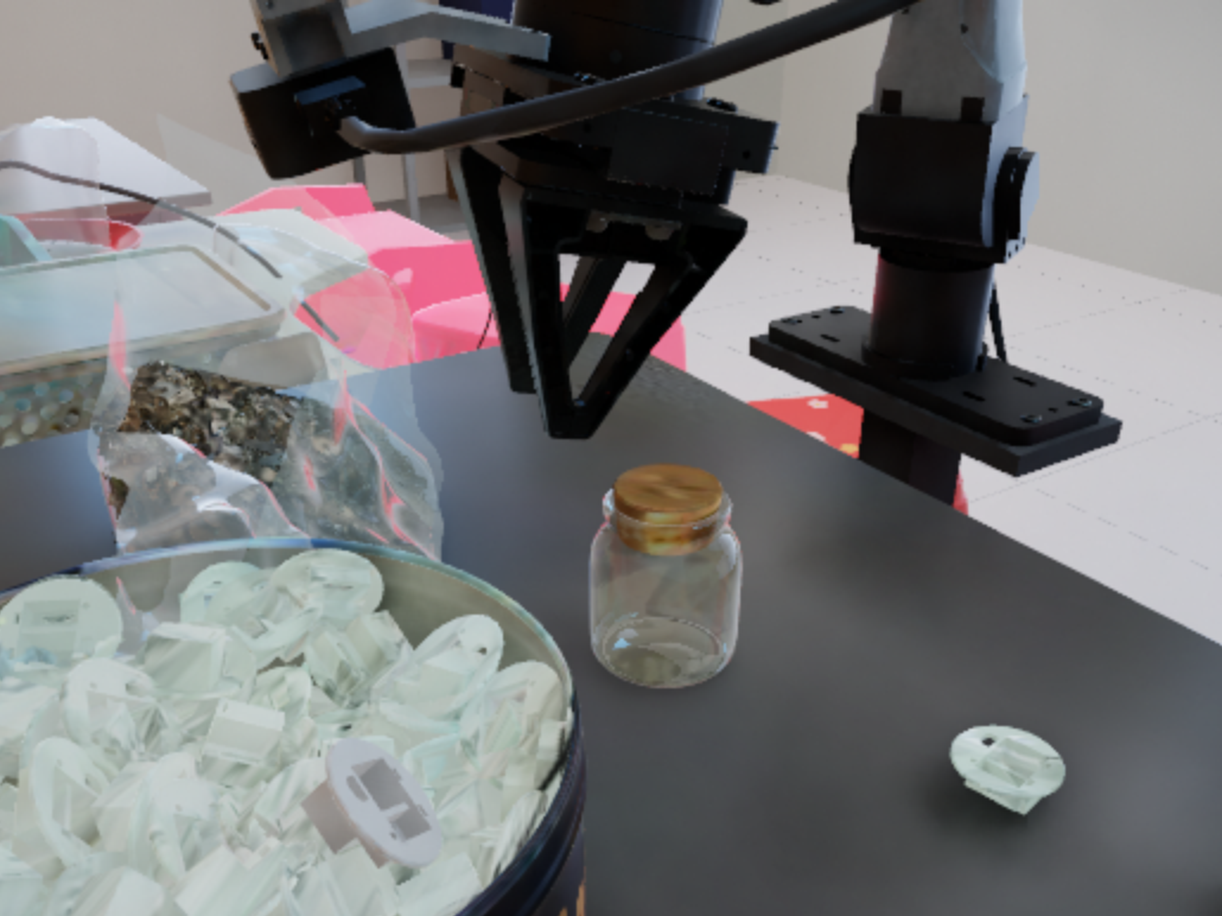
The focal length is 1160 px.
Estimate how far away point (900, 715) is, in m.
0.395
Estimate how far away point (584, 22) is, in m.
0.299
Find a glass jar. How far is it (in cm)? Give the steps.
Pixel: (689, 580)
Opposite edges: (588, 586), (740, 593)
Span in pixels = √((740 - 588)² + (593 - 586)²) = 152 px
Physical span ≈ 5.3 cm
Depth = focal length · physical span / span in pixels = 1160 · 5.3 / 152 = 40.4 cm
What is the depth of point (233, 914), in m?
0.233
